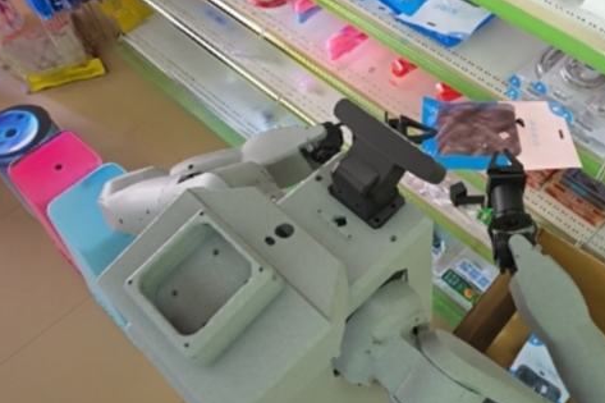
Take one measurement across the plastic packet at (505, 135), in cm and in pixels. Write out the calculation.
Real size ≈ 26.4 cm
Endpoints: (437, 133), (571, 137)
Size in pixels = √((571 - 437)² + (137 - 133)²) = 134 px
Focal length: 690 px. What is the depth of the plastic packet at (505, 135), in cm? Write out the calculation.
Distance = focal length · real size / size in pixels = 690 · 26.4 / 134 = 135.9 cm
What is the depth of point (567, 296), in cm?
111.5
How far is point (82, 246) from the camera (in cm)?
204.4
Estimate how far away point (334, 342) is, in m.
0.782
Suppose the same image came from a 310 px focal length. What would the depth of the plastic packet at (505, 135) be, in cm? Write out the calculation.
Distance = focal length · real size / size in pixels = 310 · 26.4 / 134 = 61.1 cm
